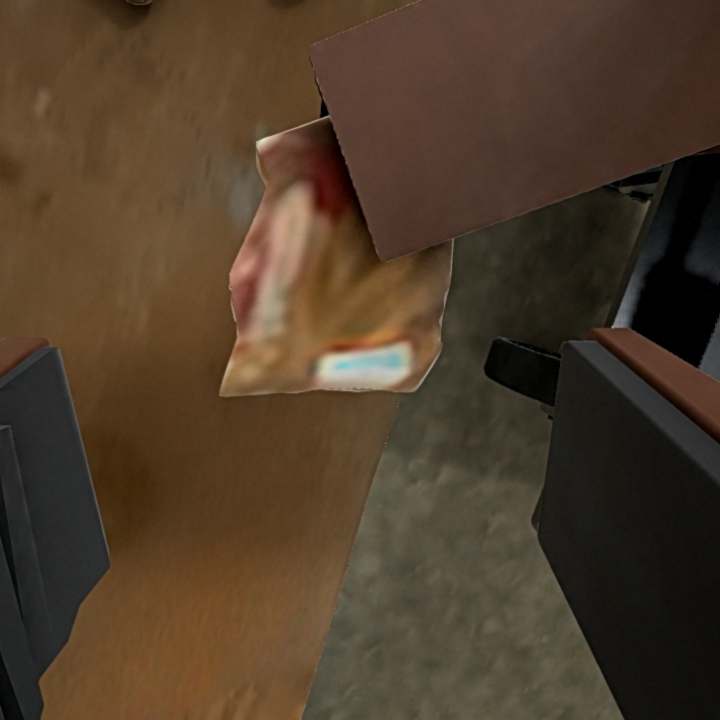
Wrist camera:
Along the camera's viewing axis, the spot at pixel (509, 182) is 7.0 centimetres out.
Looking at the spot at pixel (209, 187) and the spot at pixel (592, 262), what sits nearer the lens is the spot at pixel (209, 187).
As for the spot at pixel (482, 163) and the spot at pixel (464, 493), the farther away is the spot at pixel (464, 493).
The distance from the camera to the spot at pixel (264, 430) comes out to 20.0 centimetres.
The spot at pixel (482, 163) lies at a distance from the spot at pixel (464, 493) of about 72.6 centimetres.
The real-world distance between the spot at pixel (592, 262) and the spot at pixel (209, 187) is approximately 64.3 centimetres.
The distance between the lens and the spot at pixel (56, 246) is 17.6 centimetres.
